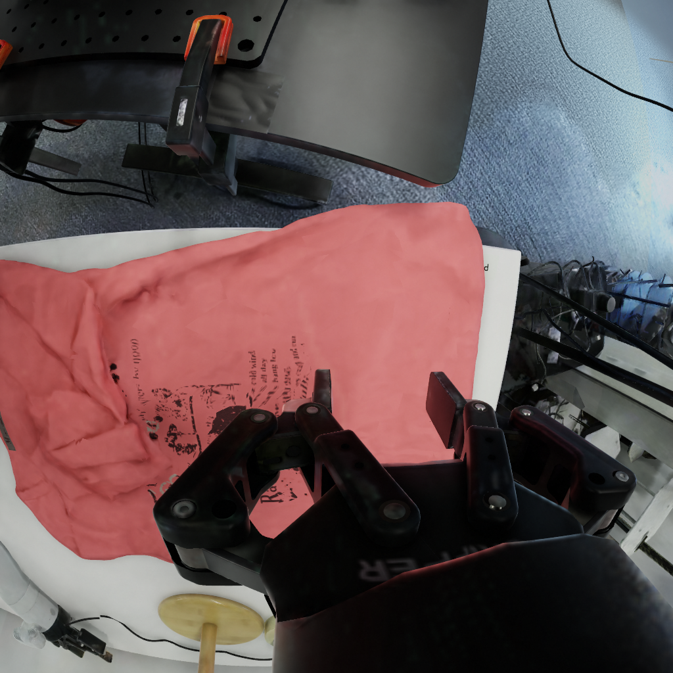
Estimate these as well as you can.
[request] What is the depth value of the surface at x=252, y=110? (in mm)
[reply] 191
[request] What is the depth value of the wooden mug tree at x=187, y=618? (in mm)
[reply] 356
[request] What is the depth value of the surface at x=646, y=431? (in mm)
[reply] 605
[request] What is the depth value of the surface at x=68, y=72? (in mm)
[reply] 150
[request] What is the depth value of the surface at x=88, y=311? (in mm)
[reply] 239
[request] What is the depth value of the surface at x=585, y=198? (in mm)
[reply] 1072
